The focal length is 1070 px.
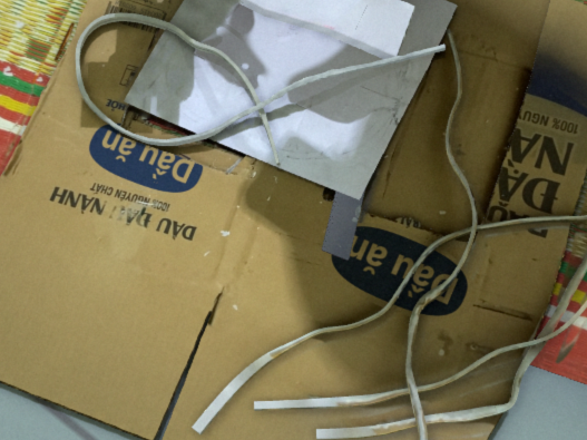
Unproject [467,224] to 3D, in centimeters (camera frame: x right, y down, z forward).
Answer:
(17.5, 0.4, 107.7)

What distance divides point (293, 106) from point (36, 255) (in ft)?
0.998

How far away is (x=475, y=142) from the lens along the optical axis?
110.5cm

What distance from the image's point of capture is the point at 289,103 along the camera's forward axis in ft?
3.676

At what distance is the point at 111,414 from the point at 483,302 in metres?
0.377

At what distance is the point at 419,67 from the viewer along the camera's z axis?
44.50 inches

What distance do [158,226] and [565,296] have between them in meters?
0.410

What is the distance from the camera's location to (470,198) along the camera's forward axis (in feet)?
3.494

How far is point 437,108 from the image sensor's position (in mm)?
1119

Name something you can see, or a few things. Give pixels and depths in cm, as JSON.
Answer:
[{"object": "white strip", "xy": [373, 398], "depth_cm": 101.0}, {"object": "white foam board offcut", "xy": [320, 7], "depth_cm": 115.1}, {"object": "long thin strip", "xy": [93, 107], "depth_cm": 111.6}]

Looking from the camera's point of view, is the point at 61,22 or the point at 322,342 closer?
the point at 322,342

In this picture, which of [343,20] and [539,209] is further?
[343,20]

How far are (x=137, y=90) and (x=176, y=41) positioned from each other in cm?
7.0

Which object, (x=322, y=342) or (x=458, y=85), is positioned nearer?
(x=322, y=342)

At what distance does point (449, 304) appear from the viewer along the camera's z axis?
3.432ft

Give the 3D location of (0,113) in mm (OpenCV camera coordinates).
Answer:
(-311, -113, 1141)

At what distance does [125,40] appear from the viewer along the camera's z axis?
45.37 inches

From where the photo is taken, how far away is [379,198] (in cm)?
108.9
